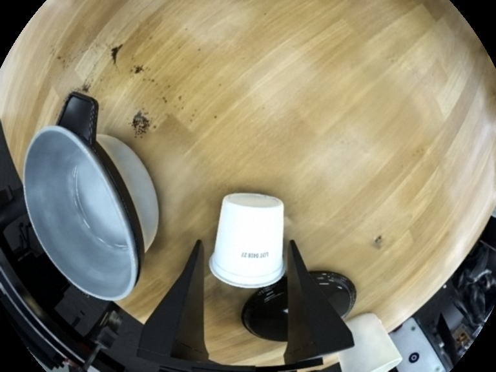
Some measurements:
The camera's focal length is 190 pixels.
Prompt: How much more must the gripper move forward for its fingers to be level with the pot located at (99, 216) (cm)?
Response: 1.4 cm

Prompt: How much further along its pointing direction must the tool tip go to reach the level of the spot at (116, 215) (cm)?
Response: 1.4 cm

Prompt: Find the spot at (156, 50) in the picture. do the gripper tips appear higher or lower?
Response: lower

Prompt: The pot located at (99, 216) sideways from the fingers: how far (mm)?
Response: left by 135 mm

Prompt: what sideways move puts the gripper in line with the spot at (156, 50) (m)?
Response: left by 0.064 m

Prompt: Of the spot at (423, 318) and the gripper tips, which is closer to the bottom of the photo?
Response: the spot at (423, 318)

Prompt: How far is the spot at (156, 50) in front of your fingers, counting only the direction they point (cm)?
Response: 5.7 cm

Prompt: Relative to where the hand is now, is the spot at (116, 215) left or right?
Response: left

